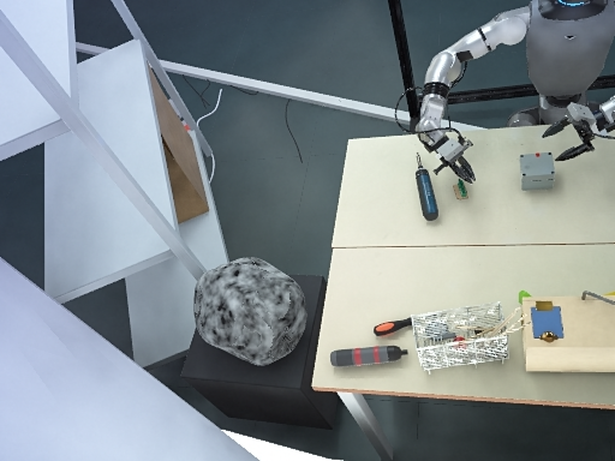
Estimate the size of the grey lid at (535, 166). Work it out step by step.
Actual size ≈ 8.1 cm
Edge pixels: (520, 168), (553, 165)
Size in pixels = √((553 - 520)² + (168 - 165)²) = 33 px
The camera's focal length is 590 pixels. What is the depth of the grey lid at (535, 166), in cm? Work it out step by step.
Depth = focal length × actual size / size in pixels = 590 × 8.1 / 33 = 144.8 cm
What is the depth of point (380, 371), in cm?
138.8
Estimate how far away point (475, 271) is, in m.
1.47
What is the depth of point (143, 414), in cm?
71.1
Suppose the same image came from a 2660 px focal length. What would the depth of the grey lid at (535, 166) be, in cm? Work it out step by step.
Depth = focal length × actual size / size in pixels = 2660 × 8.1 / 33 = 652.9 cm
